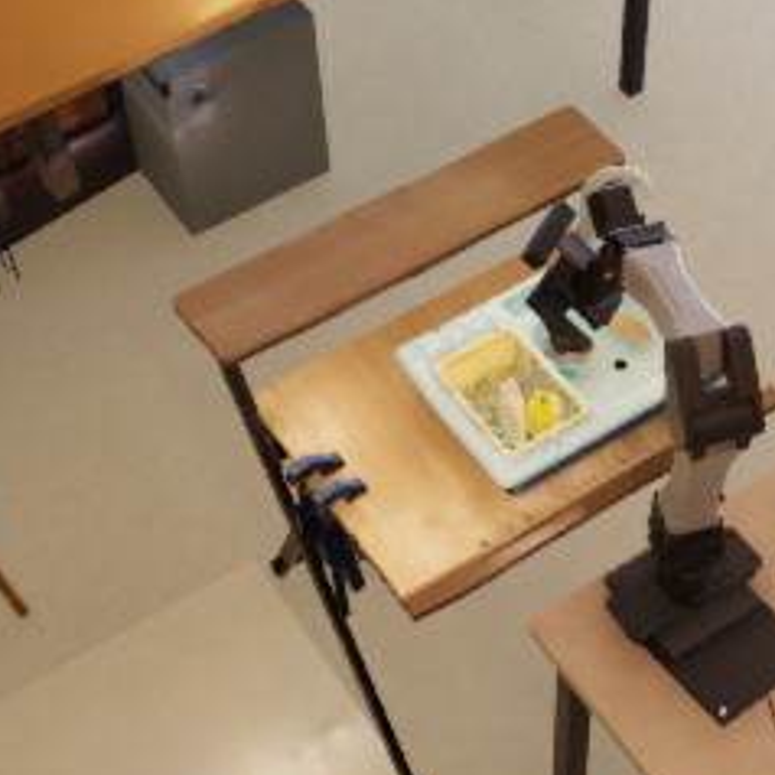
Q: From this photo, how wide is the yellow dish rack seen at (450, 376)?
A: The yellow dish rack seen at (450, 376): about 0.12 m.
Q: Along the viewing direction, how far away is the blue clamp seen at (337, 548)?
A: Depth: 2.41 m.
